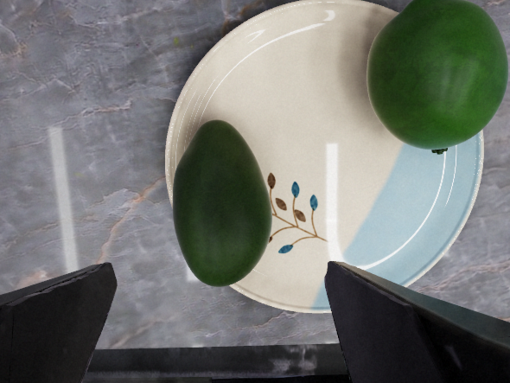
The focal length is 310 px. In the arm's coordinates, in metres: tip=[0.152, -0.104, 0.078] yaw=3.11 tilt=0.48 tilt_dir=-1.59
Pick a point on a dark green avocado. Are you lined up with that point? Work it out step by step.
Dark green avocado: pixel (224, 255)
Spot straight below the gripper: (223, 211)
Offset right in the image ≈ 0.001 m
Offset up in the image ≈ -0.023 m
Image right, in the arm's axes = (cos(yaw), sin(yaw)) = (cos(3.11), sin(3.11)) = (-1.000, 0.032)
Image up, in the arm's axes = (-sin(yaw), cos(yaw)) = (-0.032, -1.000)
Move = offset right × image right + offset up × image up = 0.001 × (-1.000, 0.032) + (-0.023) × (-0.032, -1.000) = (0.000, 0.023) m
Target = tip + move = (0.152, -0.104) + (0.000, 0.023) = (0.152, -0.081) m
Length of the move = √(0.000² + 0.023²) = 0.023 m
Lined up (within 0.02 m)? 0.023 ≥ 0.02, so no
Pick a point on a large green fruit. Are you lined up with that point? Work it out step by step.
Large green fruit: pixel (433, 53)
Spot straight below the gripper: (223, 211)
Offset right in the image ≈ 0.100 m
Offset up in the image ≈ 0.077 m
Image right, in the arm's axes = (cos(yaw), sin(yaw)) = (cos(3.11), sin(3.11)) = (-1.000, 0.032)
Image up, in the arm's axes = (-sin(yaw), cos(yaw)) = (-0.032, -1.000)
Move = offset right × image right + offset up × image up = 0.100 × (-1.000, 0.032) + 0.077 × (-0.032, -1.000) = (-0.102, -0.074) m
Target = tip + move = (0.152, -0.104) + (-0.102, -0.074) = (0.050, -0.178) m
Length of the move = √((-0.102)² + (-0.074)²) = 0.126 m
Lined up (within 0.02 m)? 0.126 ≥ 0.02, so no
